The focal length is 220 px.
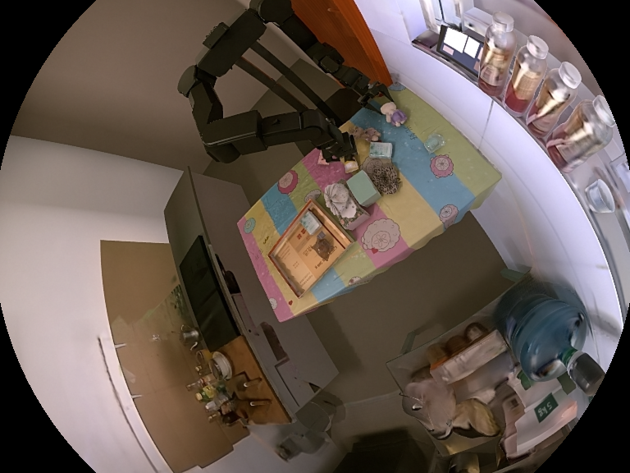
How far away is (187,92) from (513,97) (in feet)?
3.02

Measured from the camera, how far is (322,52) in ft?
2.28

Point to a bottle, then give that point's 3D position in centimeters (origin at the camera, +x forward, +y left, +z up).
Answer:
[549,148], at (22.7, -44.8, 16.9)

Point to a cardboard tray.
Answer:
(293, 256)

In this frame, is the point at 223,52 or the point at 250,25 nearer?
the point at 250,25

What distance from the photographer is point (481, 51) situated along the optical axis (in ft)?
0.81

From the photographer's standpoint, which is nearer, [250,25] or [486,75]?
[486,75]

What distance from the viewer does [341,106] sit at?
1.40m

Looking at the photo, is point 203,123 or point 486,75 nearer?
point 486,75

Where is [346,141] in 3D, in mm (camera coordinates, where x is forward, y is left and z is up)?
(641, -98, 294)

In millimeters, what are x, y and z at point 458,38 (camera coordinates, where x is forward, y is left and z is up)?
(272, -314, 435)

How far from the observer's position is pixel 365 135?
713mm

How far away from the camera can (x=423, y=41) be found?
36.0 centimetres

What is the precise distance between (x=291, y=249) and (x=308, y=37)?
2.904 feet

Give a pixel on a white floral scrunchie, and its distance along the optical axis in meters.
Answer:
[337, 193], 0.712 meters

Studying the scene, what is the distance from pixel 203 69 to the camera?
0.55 meters

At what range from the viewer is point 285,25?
0.54 m

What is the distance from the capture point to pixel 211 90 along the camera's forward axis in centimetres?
57.2

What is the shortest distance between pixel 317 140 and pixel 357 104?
1034 mm

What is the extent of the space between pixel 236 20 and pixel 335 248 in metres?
0.88
